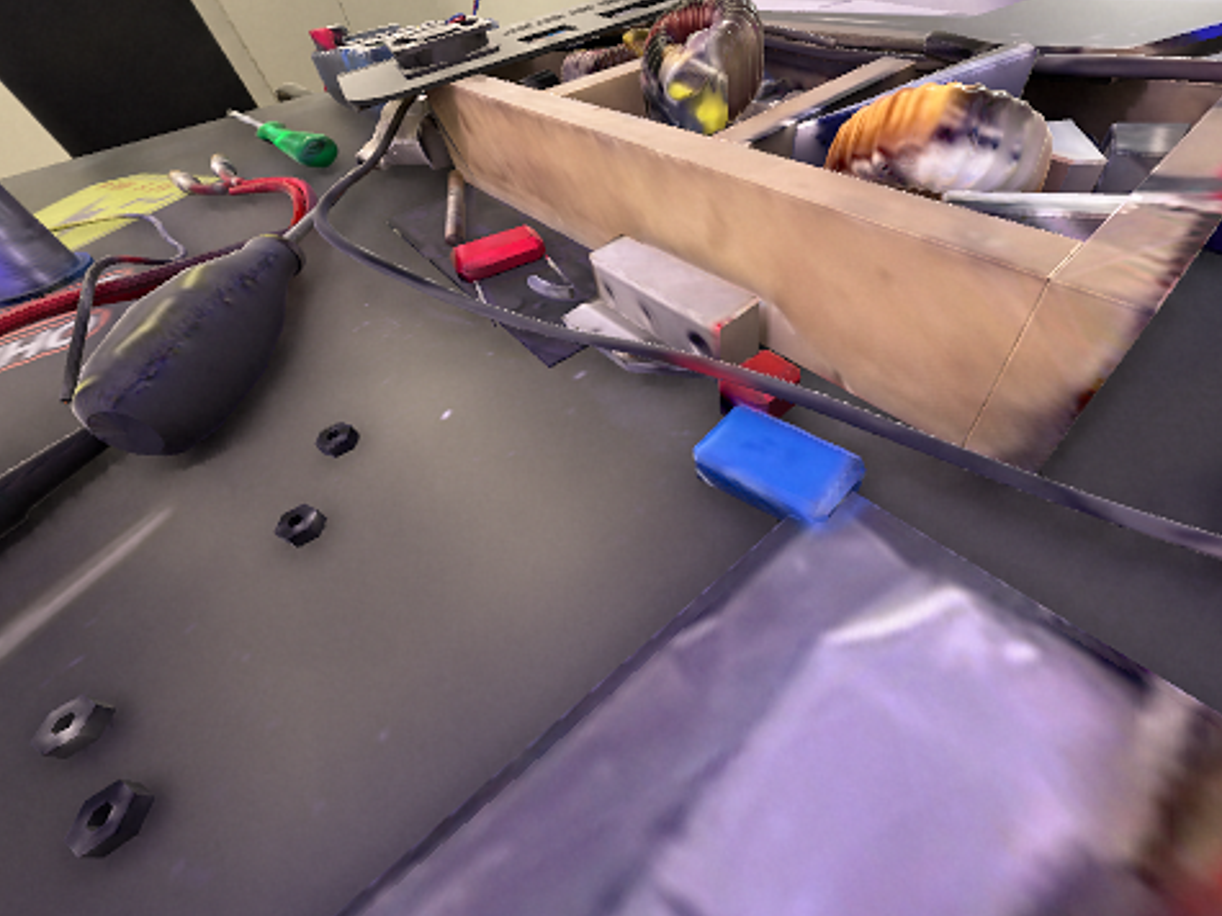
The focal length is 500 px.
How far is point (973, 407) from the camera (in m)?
0.10
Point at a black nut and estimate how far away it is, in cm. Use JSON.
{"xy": [93, 827], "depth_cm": 7.6}
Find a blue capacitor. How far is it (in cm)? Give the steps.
Location: (762, 456)
Edge pixels: (707, 432), (843, 500)
Size in the image = √((843 − 707)² + (500 − 432)²) = 152 px
Real size ≈ 3.0 cm
Distance = focal length × real size / size in the image = 500 × 3.0 / 152 = 9.9 cm
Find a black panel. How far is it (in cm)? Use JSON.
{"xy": [474, 50], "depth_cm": 20.6}
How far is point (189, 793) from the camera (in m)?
0.08
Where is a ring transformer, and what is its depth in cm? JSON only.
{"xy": [690, 78], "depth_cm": 14.5}
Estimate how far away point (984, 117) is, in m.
0.09
